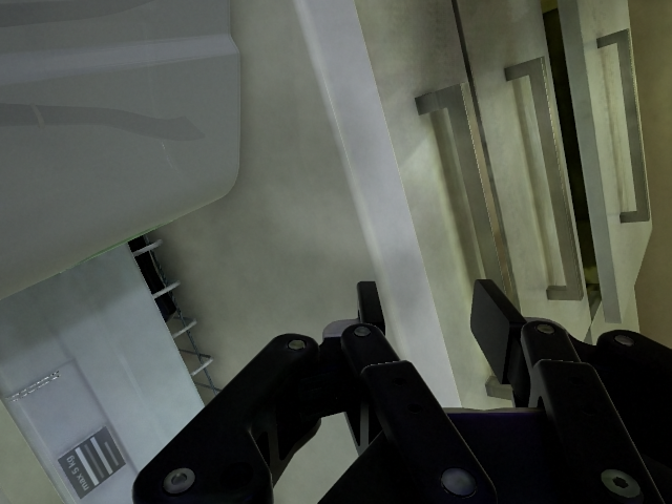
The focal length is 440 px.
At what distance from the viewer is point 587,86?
0.49 metres

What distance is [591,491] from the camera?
0.227 feet

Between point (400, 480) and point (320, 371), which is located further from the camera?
point (320, 371)

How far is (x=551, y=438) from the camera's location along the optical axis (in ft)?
0.29

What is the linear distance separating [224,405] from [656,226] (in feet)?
3.33

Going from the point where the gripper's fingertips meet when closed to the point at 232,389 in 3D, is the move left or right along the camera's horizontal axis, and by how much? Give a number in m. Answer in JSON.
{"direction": "left", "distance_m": 0.058}

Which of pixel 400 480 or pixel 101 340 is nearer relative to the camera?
pixel 400 480

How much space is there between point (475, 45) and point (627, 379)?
0.31 m

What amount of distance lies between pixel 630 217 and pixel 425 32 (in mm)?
437

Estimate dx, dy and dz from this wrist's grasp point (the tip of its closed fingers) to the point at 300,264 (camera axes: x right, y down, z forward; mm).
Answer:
(-54, -12, 76)

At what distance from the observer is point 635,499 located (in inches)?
2.64

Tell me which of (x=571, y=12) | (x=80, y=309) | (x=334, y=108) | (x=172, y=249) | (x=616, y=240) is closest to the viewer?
(x=334, y=108)

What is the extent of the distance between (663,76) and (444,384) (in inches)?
32.28

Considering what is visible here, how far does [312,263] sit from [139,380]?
158 millimetres

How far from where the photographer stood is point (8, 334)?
9.84 inches

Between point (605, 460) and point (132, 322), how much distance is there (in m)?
0.29

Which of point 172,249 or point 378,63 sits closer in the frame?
point 378,63

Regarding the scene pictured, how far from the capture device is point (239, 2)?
0.652 feet

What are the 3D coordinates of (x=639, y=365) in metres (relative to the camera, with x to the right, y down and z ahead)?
(0.075, 0.028, 0.109)

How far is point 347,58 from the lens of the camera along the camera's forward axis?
0.20m

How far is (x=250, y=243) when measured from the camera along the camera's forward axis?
0.27 meters

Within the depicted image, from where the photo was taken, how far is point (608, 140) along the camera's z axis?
1.803ft

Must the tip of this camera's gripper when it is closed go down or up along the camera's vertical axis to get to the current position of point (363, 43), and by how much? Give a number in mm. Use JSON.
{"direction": "up", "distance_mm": 118}

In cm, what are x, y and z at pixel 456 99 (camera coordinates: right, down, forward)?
(7.4, -9.4, 27.0)

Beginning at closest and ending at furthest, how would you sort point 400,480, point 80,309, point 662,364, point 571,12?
point 400,480 < point 662,364 < point 80,309 < point 571,12

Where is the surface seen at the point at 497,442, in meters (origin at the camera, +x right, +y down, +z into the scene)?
(0.032, 0.038, 0.087)

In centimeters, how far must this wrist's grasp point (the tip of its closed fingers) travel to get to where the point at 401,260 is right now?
5.8
